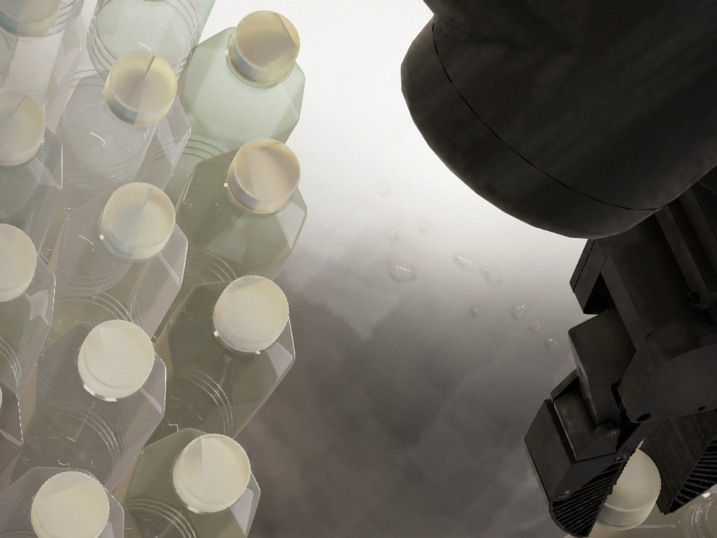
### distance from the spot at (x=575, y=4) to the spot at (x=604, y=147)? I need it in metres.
0.036 metres

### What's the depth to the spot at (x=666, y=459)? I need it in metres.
0.784 metres

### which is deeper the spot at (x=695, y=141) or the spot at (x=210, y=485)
the spot at (x=210, y=485)

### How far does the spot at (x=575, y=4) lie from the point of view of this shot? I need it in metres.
0.491 metres

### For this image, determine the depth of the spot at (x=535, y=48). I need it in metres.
0.500 metres

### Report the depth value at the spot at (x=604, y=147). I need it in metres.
0.503 metres

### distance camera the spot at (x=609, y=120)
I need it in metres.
0.499 metres

